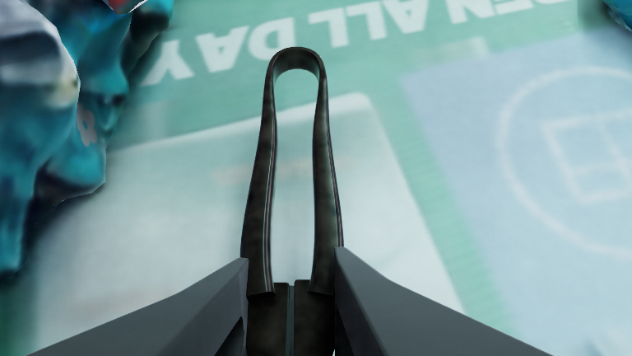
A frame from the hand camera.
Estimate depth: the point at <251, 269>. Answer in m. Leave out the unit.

0.113

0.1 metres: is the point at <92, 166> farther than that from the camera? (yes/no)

yes

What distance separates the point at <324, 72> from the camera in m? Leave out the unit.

0.141

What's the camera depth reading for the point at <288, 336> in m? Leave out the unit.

0.109

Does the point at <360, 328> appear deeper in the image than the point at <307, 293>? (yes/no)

no

